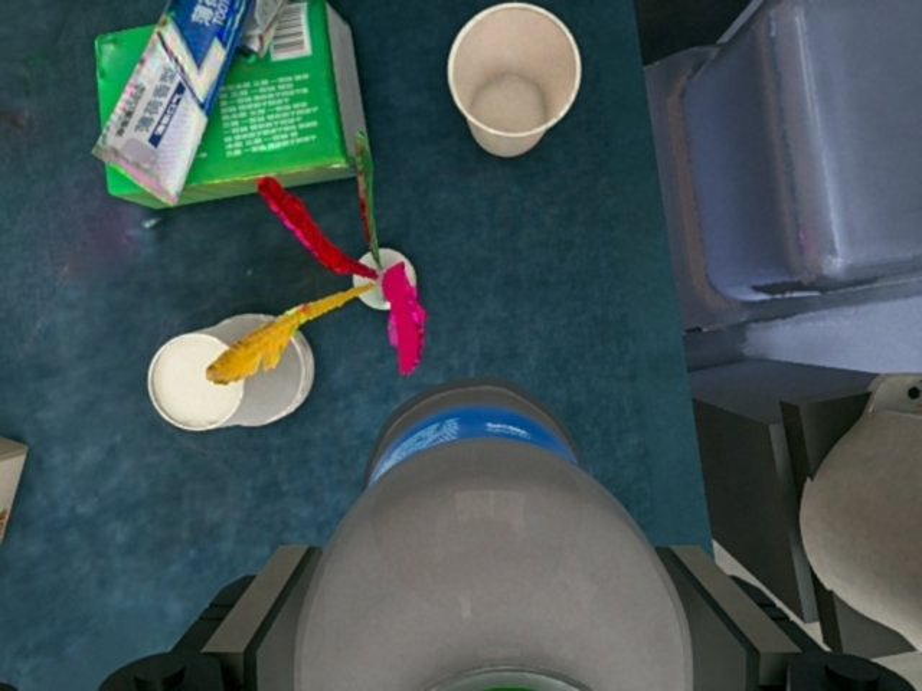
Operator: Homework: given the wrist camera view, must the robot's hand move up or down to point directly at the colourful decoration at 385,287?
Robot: It has to go up to point at the colourful decoration at 385,287.
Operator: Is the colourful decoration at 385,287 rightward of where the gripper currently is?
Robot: no
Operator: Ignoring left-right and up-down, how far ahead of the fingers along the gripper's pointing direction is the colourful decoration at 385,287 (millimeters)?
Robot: About 281 mm along the axis.
